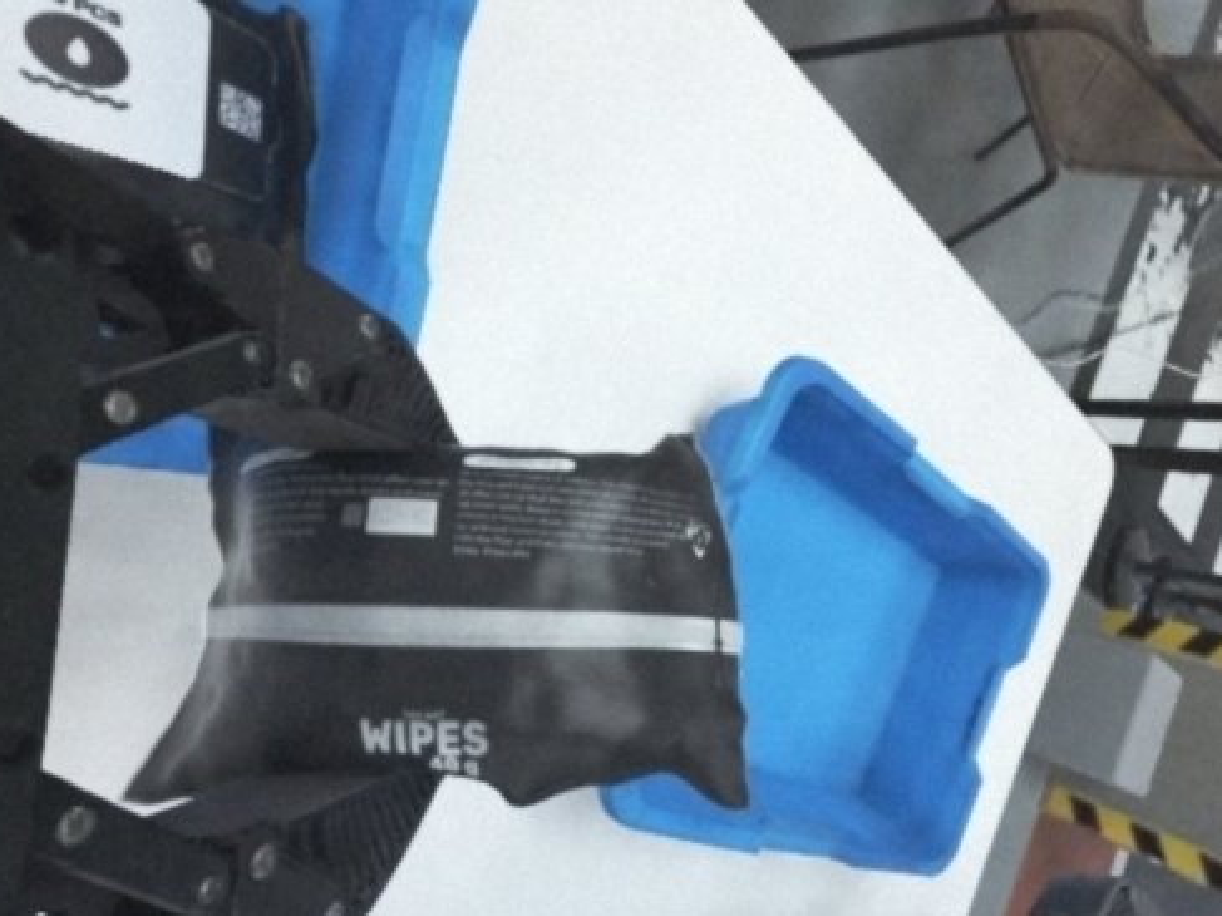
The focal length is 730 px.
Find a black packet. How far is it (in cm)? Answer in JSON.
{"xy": [560, 585], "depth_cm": 15.1}
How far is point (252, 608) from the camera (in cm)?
15.6
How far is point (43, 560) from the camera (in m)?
0.065
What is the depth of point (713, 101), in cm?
39.5
